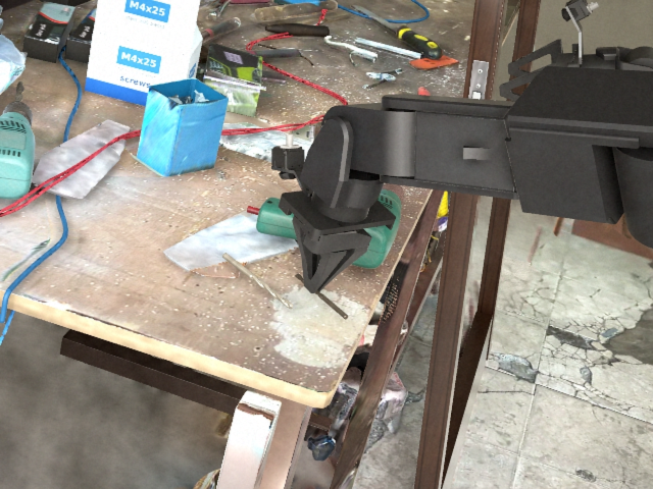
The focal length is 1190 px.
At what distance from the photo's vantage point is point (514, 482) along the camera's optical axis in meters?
2.41

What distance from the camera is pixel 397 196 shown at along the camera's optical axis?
1.37 metres

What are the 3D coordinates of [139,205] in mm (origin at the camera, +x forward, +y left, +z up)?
(1305, 206, 43)

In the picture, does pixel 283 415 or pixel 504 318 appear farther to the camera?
pixel 504 318

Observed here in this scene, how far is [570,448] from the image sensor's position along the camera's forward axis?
2559mm

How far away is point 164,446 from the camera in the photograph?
7.399ft

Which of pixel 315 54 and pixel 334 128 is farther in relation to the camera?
pixel 315 54

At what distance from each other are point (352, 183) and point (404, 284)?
91.6 cm

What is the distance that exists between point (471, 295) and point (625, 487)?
73.7 centimetres

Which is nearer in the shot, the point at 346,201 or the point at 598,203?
the point at 598,203

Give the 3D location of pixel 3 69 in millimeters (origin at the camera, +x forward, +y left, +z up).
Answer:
(1394, 379, 205)

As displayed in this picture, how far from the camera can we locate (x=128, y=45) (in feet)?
4.96

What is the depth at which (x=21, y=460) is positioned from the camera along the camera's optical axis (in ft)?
6.99

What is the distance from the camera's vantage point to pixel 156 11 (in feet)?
4.88

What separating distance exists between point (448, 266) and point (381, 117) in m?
0.77

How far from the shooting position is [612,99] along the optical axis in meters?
0.91

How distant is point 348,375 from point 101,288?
135.5 cm
